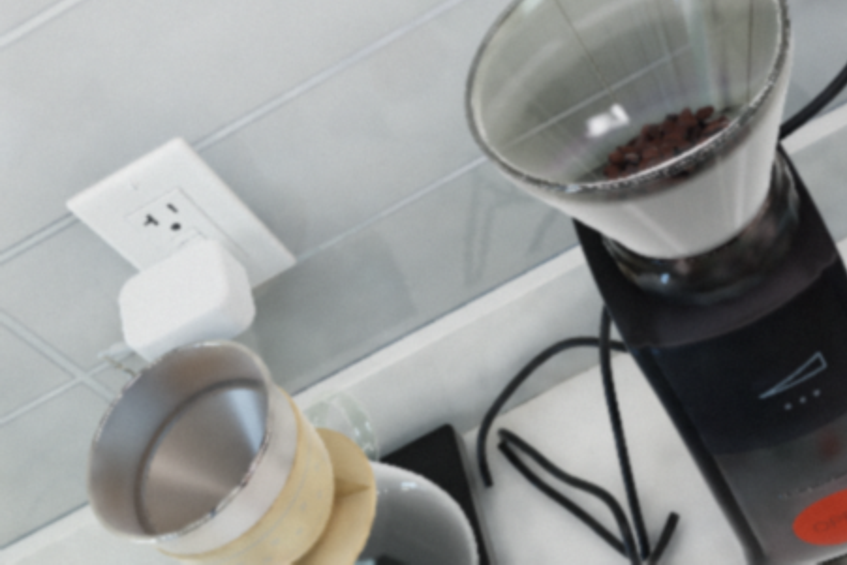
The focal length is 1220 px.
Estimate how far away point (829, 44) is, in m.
0.69
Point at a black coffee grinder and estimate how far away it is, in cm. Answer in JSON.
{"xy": [799, 475], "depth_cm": 59.5}
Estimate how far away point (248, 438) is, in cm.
66.2
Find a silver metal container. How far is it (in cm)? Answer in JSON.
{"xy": [177, 470], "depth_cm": 65.3}
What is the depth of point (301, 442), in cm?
61.2
